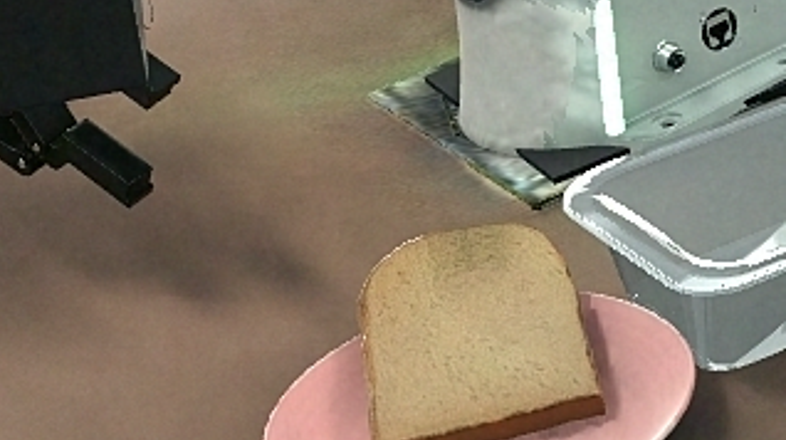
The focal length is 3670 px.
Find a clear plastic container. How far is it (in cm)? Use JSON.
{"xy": [718, 206], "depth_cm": 172.4}
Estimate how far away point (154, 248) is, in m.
1.98
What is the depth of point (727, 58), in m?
1.97
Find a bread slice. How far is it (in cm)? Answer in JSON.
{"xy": [436, 334], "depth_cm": 174.5}
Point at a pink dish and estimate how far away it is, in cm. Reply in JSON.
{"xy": [327, 396], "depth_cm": 175.5}
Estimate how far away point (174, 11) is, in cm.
226.2
